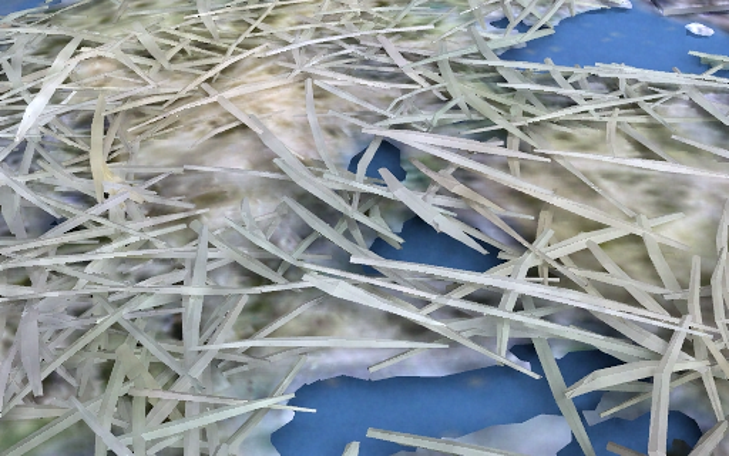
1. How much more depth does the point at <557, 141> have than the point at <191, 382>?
0.075 m.
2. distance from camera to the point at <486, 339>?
0.216 m.
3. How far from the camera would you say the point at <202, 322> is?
0.224 m.
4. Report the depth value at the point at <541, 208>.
0.253 m.
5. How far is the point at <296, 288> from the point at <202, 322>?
0.021 m.
